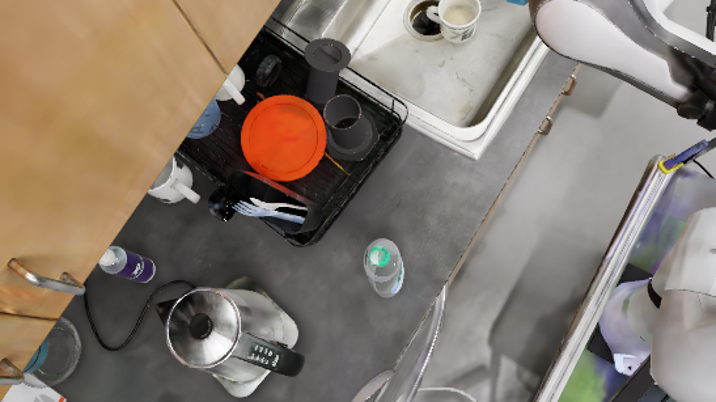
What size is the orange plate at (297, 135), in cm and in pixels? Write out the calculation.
Actual span ≈ 15.6 cm
Opposite edges: (283, 95), (283, 181)
Span in the image = 181 - 95 = 86 px
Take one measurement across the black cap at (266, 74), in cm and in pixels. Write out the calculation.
Actual span ≈ 6.3 cm
Opposite edges: (261, 86), (276, 56)
Span in the image = √((276 - 261)² + (86 - 56)²) = 34 px
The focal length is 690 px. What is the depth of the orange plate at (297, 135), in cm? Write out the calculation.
Depth = focal length × actual span / span in the image = 690 × 15.6 / 86 = 125.2 cm
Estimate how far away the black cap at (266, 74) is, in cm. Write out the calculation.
Depth = focal length × actual span / span in the image = 690 × 6.3 / 34 = 127.9 cm
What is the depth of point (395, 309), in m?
1.205
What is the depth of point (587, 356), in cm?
120.0
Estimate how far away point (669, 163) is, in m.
1.238
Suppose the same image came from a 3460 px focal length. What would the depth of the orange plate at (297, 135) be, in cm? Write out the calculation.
Depth = focal length × actual span / span in the image = 3460 × 15.6 / 86 = 627.6 cm
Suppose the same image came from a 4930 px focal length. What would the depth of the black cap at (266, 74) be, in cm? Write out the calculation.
Depth = focal length × actual span / span in the image = 4930 × 6.3 / 34 = 913.5 cm
